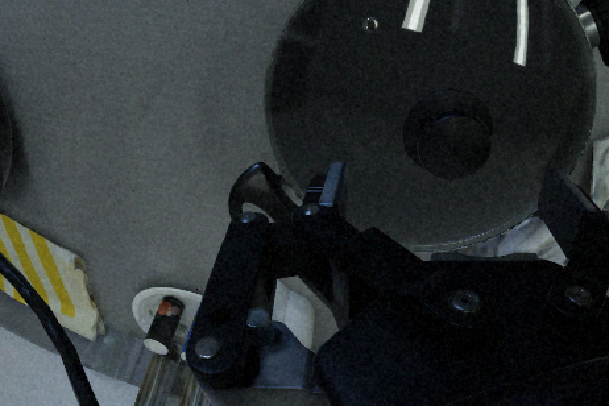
Q: Give the lateral move that would center the gripper on pixel 145,85.
A: Left by 27.8 centimeters.
Q: How far forward of the tool tip is pixel 145,85, along the tool axis?
A: 19.4 centimeters.
Q: Pixel 145,85: how far above or below the gripper axis, as the wrist camera sees it?
A: Up by 0.6 centimeters.
